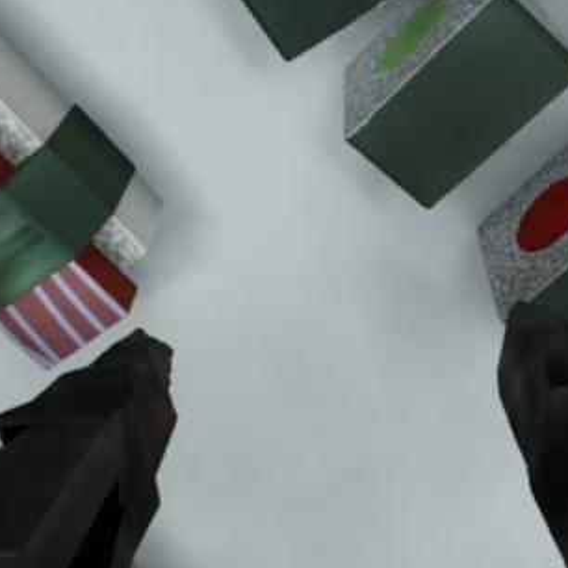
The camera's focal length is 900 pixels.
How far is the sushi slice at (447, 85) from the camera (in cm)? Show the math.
True span ~ 4.0 cm
Opposite edges: (371, 162), (533, 0)
Span in the image = sqrt((533 - 371)**2 + (162 - 0)**2) = 229 px
Distance from the camera = focal length * true span / span in the image = 900 * 4.0 / 229 = 15.7 cm
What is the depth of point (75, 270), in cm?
17.4
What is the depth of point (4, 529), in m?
0.080
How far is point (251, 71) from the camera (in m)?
0.188
